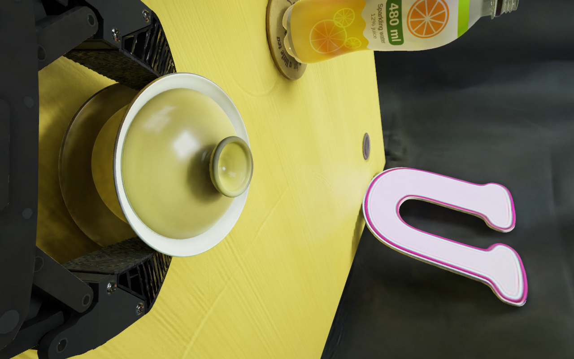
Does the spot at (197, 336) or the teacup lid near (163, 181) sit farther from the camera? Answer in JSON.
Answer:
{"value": "spot at (197, 336)"}
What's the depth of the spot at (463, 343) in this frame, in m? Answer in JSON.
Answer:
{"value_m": 0.509}
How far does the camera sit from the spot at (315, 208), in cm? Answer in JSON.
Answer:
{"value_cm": 45.5}
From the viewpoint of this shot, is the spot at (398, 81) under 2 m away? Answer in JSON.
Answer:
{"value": true}
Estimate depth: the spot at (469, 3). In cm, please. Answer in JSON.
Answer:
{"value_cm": 25.9}
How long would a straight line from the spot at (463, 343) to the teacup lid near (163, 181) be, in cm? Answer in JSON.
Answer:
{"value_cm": 56.1}
